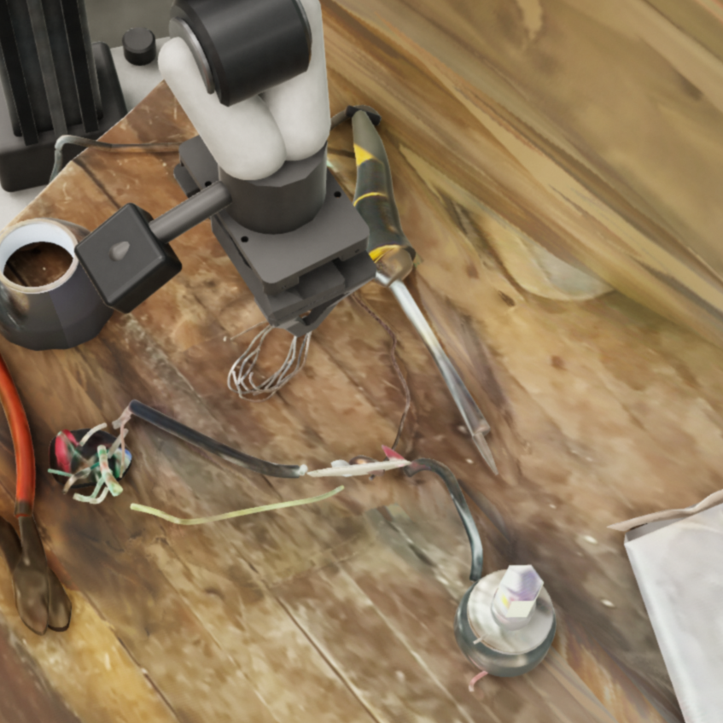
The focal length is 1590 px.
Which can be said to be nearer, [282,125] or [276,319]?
[282,125]

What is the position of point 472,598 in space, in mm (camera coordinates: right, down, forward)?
(62, 132, 883)

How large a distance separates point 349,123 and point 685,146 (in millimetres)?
227

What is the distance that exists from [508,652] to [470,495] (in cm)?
11.3

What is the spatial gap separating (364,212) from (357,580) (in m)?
0.23

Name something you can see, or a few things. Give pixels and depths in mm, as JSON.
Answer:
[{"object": "orange handled pliers", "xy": [36, 579], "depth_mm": 904}, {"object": "led headlight bulb", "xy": [518, 604], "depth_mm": 845}, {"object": "black tape roll", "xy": [81, 320], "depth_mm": 964}, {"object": "silver wire coil", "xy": [294, 371], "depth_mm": 976}]

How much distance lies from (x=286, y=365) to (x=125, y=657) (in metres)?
0.20

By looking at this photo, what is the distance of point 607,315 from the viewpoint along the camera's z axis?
1010mm

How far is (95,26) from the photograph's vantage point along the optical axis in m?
2.21

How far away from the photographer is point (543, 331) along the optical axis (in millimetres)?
1003

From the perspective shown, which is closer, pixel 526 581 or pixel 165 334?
pixel 526 581

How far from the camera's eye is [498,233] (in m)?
1.03

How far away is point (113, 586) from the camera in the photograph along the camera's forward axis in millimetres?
913

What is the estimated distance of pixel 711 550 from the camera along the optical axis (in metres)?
0.92

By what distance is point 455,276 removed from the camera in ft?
3.34

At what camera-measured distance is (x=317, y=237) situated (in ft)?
2.76

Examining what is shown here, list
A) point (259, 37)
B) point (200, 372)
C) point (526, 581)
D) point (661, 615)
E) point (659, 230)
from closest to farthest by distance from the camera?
point (259, 37) < point (526, 581) < point (661, 615) < point (200, 372) < point (659, 230)

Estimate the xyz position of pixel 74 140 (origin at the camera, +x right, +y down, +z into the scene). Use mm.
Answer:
(-187, -144, 1035)
